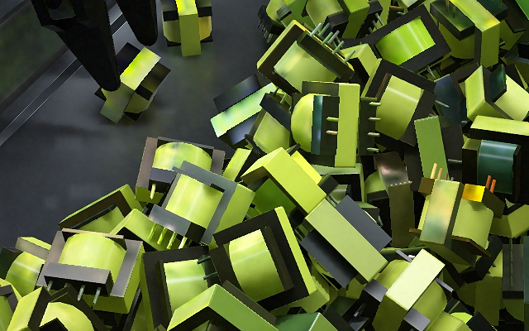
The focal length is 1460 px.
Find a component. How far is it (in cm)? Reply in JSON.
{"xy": [142, 87], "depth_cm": 53.6}
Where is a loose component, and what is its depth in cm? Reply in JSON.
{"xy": [219, 197], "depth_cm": 39.4}
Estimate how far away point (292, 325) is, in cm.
37.3
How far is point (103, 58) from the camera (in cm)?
51.8
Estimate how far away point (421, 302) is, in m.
0.392
